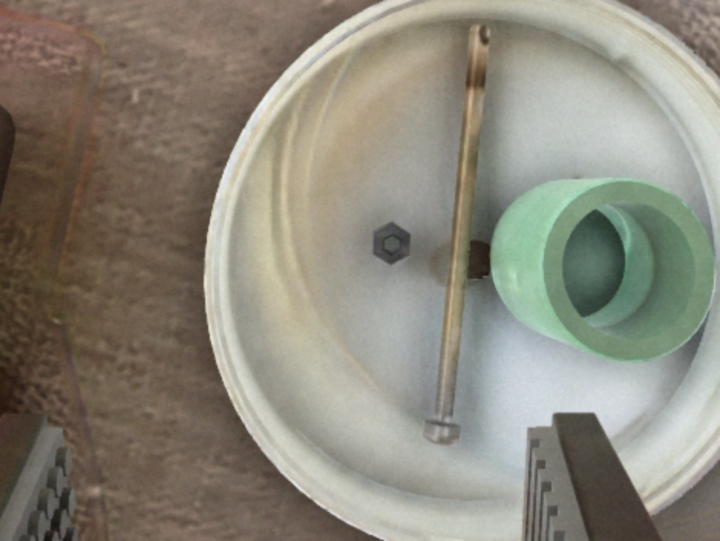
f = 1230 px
**Question:** Could you tell me the width of the green pipe fitting in centimeters?
**Answer:** Around 2.8 centimeters, I'd say.

**Question:** Along the viewing direction, how far away is the long bolt in centimeters?
**Answer:** 21.4 centimeters, roughly.

**Question:** What's the depth of the small nut in this frame in centimeters?
**Answer:** 21.3 centimeters.

